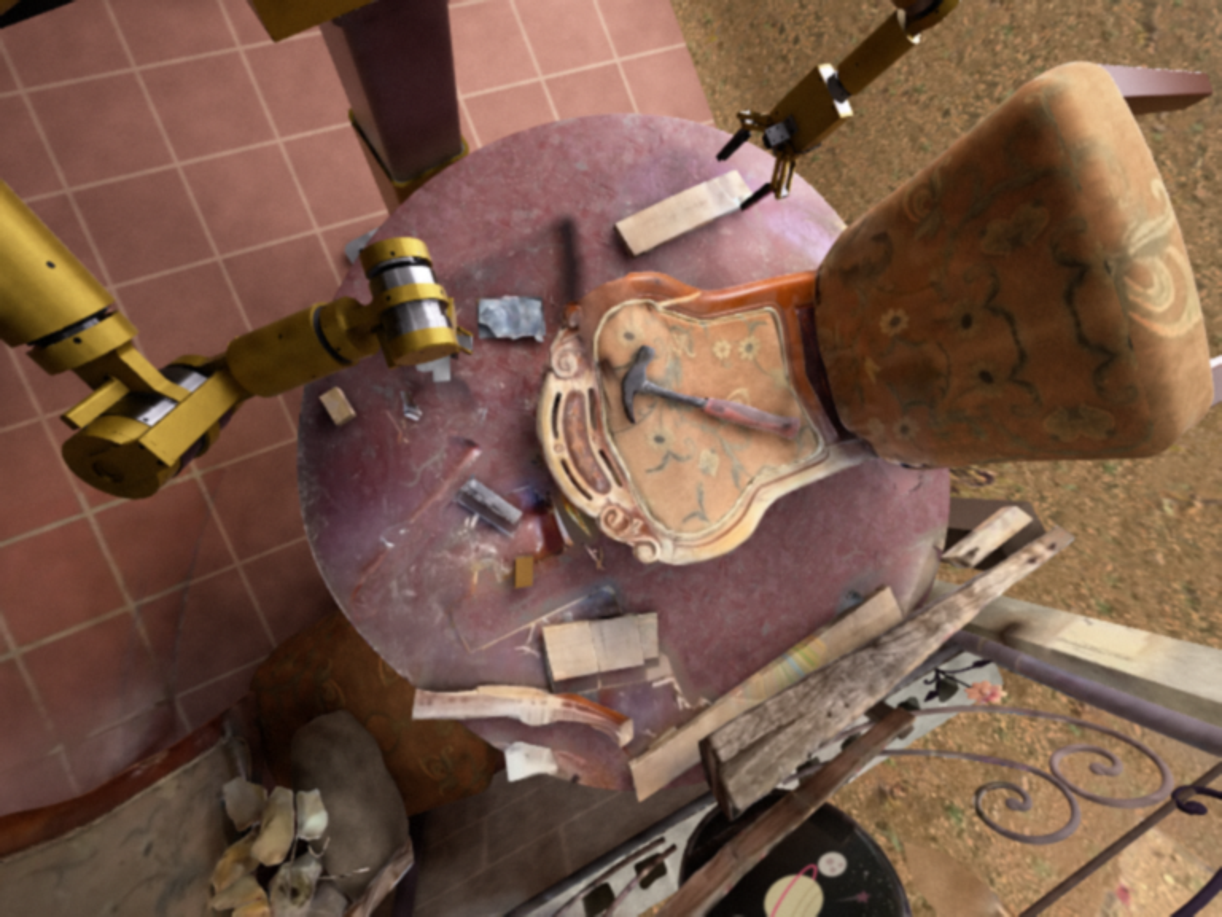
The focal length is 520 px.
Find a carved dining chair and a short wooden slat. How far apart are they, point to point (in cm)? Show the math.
Carved dining chair: at (1025, 230), depth ≈ 66.2 cm
Short wooden slat: at (630, 636), depth ≈ 94.8 cm
Offset across the image ≈ 78.8 cm
Depth offset = 94.8 − 66.2 = 28.6 cm
Total distance = √(offset across the image² + depth offset²) = √(78.8² + 28.6²) = 83.8 cm
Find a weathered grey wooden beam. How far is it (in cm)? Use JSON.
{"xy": [793, 714], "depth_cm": 90.4}
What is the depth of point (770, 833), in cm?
91.6
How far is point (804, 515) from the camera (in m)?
1.055
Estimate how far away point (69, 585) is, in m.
1.434
